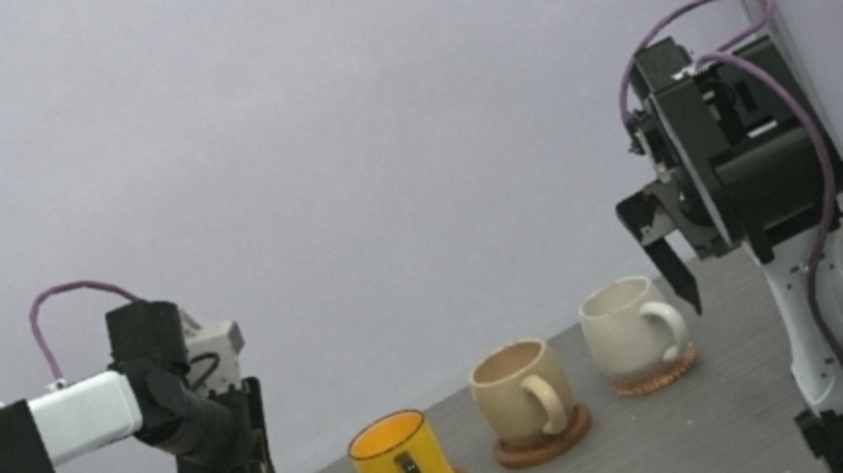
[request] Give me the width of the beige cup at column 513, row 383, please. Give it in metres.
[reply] 0.10 metres
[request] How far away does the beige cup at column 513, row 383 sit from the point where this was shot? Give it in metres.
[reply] 2.06 metres
